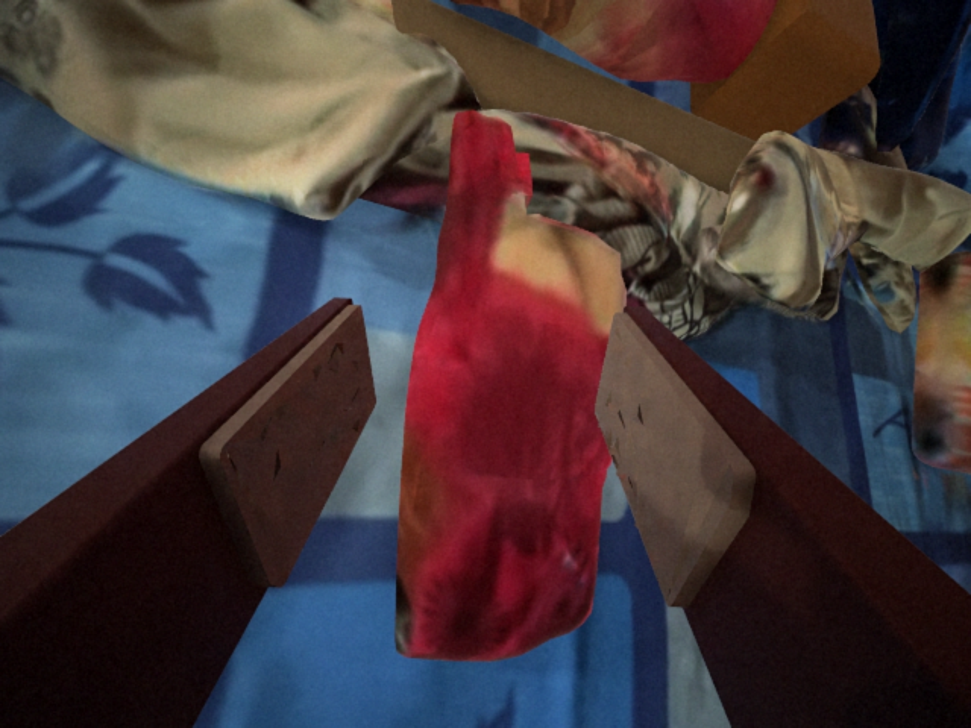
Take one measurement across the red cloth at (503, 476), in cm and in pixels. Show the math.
Real size: about 17.7 cm
Endpoints: (486, 661), (532, 181)
Apparent size = sqrt((532 - 486)^2 + (661 - 181)^2) = 482 px
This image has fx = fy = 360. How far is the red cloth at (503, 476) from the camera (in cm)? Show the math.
Depth = focal length * real size / apparent size = 360 * 17.7 / 482 = 13.2 cm
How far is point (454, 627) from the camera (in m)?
0.120
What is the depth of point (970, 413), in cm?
28.4
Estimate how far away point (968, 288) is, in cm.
30.0
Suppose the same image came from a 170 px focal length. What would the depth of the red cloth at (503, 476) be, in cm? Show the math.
Depth = focal length * real size / apparent size = 170 * 17.7 / 482 = 6.2 cm
